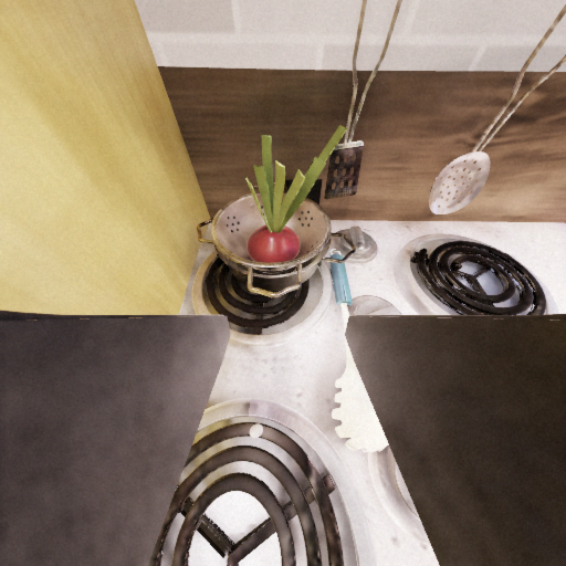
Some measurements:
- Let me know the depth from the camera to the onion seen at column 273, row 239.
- 160 mm
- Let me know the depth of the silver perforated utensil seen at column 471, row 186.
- 162 mm
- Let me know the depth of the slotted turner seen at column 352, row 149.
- 155 mm
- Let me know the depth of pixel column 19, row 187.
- 70 mm
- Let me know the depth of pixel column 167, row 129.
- 160 mm
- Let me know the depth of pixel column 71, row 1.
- 88 mm
